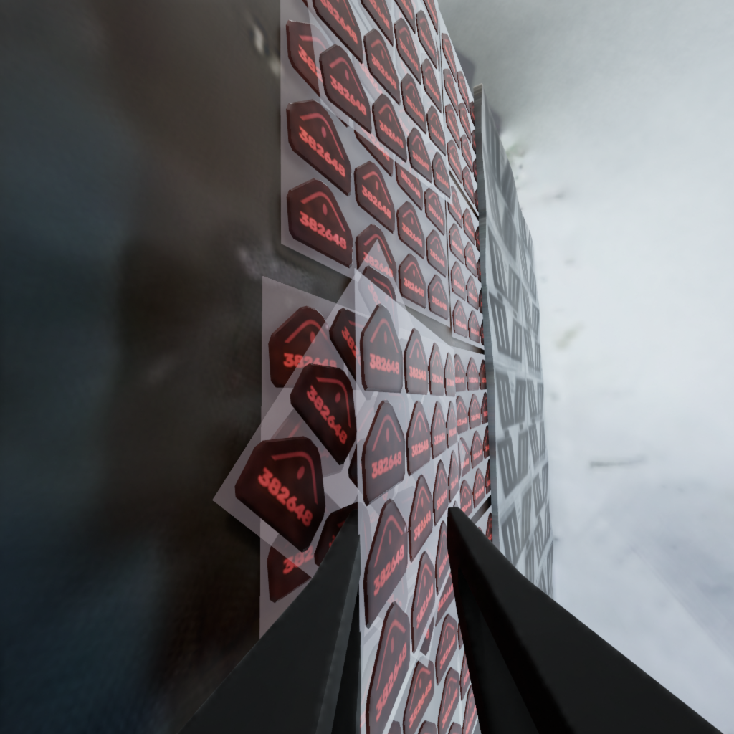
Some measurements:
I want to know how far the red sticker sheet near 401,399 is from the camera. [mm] 126
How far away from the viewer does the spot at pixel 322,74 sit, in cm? 13.4
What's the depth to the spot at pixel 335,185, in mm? 139
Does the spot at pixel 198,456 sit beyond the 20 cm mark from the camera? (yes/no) No
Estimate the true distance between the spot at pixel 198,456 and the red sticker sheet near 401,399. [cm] 6.6
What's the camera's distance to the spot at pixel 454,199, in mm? 278
